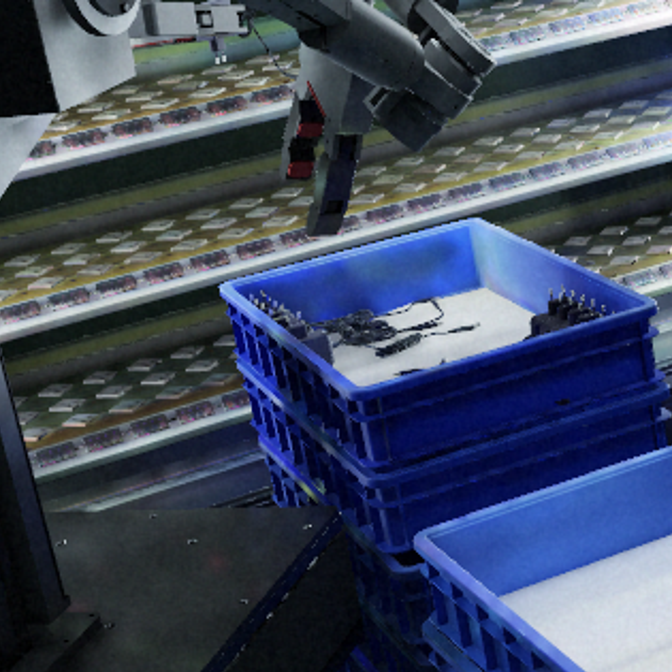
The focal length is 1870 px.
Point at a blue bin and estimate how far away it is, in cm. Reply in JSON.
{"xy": [368, 434], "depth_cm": 230.7}
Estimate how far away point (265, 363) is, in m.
2.681
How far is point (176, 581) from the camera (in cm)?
225.0
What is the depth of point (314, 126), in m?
2.587
